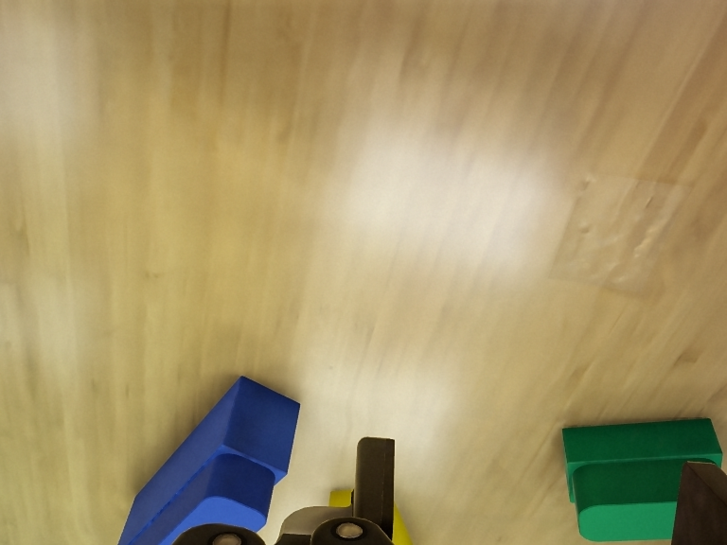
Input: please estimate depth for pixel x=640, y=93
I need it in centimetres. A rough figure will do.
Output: 22 cm
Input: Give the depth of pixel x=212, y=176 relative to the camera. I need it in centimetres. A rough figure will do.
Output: 26 cm
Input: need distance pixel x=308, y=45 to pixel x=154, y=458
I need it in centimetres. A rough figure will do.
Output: 24 cm
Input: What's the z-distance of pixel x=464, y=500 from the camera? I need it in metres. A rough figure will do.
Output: 0.37 m
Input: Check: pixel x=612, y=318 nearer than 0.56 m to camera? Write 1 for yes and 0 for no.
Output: 1
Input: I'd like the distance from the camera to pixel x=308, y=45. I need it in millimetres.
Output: 222 mm
